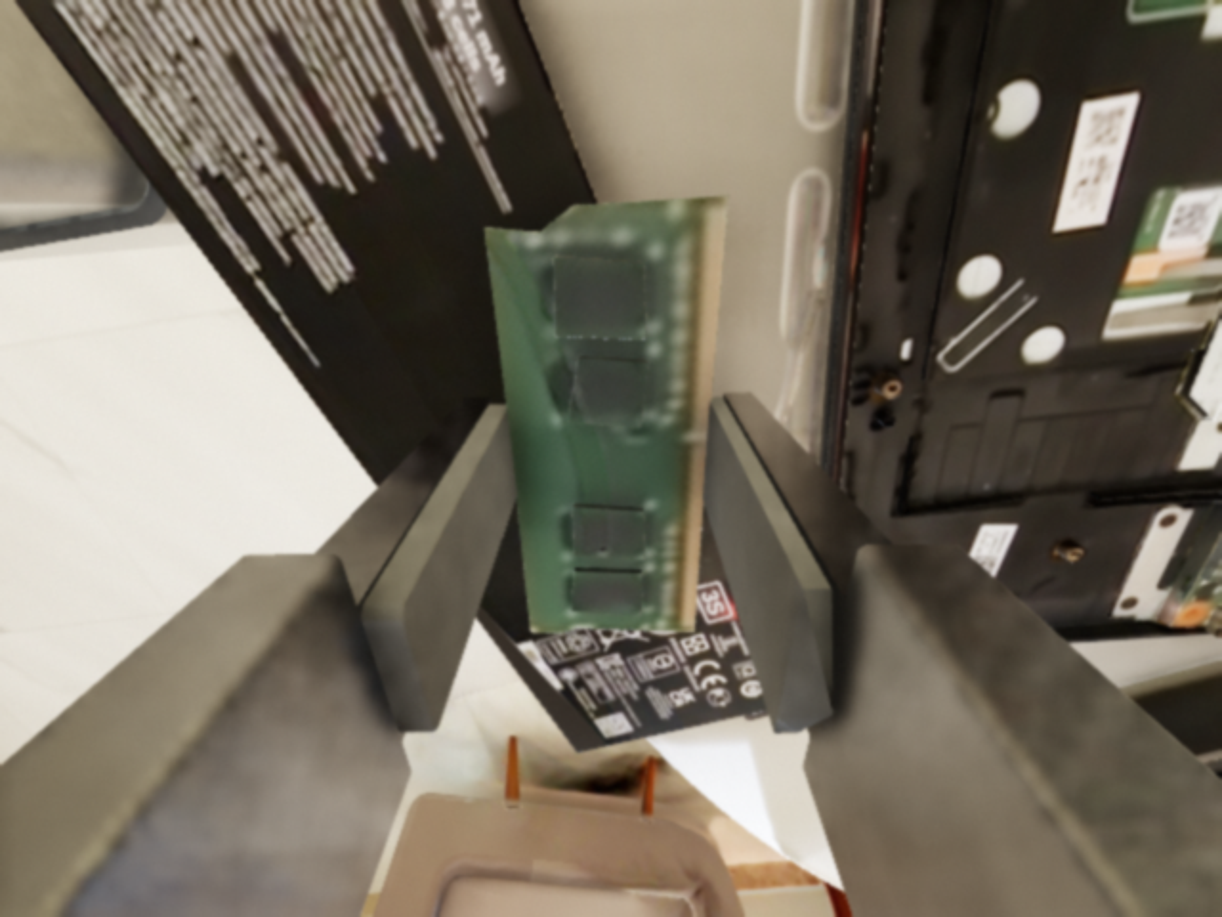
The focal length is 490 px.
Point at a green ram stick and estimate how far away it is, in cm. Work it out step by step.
Location: (619, 419)
Endpoints: (606, 202), (613, 630)
Size in the image = √((613 - 606)² + (630 - 202)²) = 428 px
Actual size ≈ 6.7 cm
Distance = focal length · actual size / size in the image = 490 · 6.7 / 428 = 7.7 cm
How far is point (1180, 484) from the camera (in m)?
0.13
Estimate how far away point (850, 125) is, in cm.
9.9
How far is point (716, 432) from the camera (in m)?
0.07
